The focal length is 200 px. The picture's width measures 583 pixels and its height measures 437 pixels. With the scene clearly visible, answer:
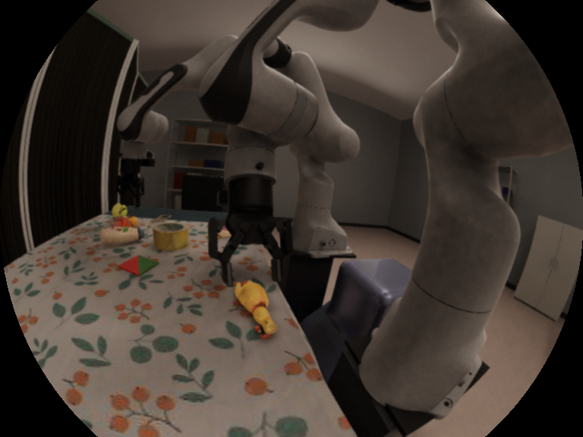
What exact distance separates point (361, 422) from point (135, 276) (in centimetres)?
45.1

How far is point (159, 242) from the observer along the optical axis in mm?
442

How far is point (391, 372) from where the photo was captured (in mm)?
151

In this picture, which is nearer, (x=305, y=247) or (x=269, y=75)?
(x=269, y=75)

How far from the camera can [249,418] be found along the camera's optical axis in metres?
0.122

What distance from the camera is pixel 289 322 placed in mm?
288

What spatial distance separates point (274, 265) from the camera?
0.327 m

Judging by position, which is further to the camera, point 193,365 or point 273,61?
point 273,61

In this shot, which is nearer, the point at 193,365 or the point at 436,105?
the point at 436,105

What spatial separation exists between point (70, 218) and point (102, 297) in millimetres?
872

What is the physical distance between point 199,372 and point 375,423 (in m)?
0.211

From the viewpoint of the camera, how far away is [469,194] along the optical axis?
123 mm

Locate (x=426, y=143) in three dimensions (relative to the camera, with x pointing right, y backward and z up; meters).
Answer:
(0.148, -0.176, 0.082)

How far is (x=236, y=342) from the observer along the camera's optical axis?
227mm

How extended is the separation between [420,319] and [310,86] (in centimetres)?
54.7

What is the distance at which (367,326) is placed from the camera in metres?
0.367

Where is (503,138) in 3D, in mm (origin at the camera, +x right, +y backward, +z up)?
(163, -83, 61)
